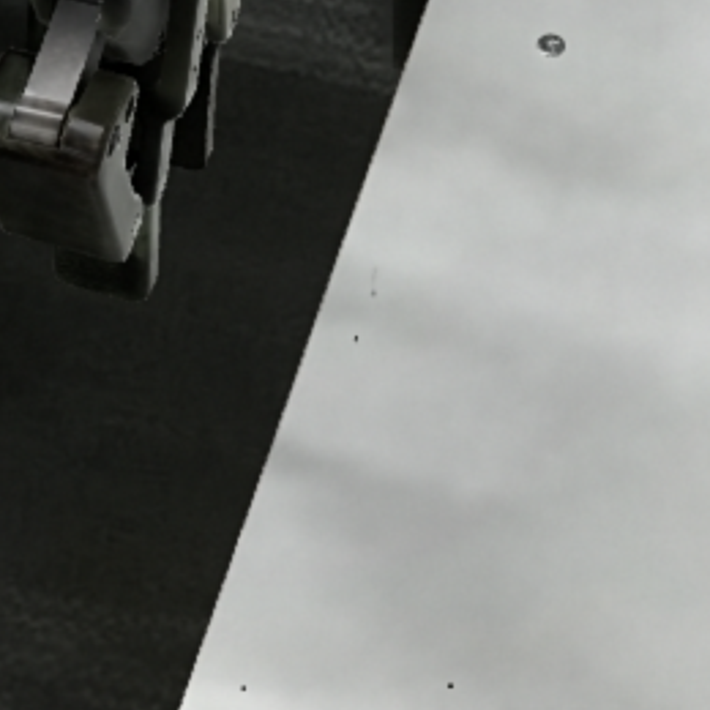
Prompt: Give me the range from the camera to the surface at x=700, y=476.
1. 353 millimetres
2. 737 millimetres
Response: 2

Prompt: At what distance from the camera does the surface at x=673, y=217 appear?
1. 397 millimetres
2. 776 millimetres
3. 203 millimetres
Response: 2

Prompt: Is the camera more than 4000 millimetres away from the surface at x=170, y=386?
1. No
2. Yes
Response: 1

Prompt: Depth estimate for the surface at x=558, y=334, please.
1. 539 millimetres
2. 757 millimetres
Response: 2

